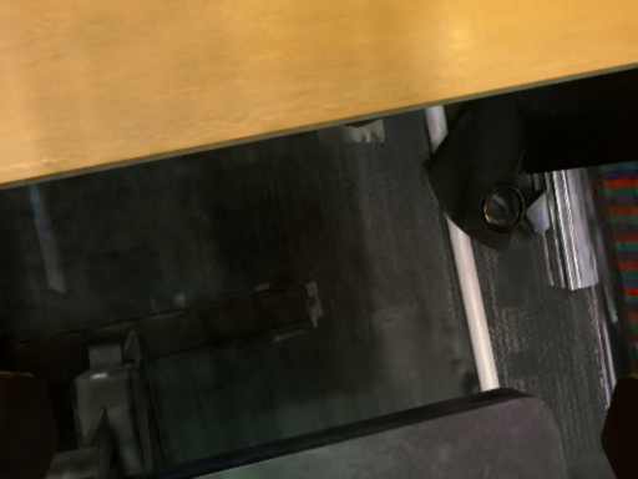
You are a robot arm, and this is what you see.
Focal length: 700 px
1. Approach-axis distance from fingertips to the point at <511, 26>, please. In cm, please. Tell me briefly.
18.9 cm ahead.
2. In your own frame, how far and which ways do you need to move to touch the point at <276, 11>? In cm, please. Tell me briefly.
Should be 1.6 cm left, 1.4 cm up and 17.5 cm forward.
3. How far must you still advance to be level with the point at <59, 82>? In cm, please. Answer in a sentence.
I'd say 15.2 cm.
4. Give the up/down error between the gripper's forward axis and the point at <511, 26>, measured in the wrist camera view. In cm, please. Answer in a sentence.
Go 0.6 cm up.
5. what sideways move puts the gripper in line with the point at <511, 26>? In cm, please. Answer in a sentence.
That's 6.9 cm right.
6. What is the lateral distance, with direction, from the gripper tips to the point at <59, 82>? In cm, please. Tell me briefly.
Maybe 8.6 cm left.
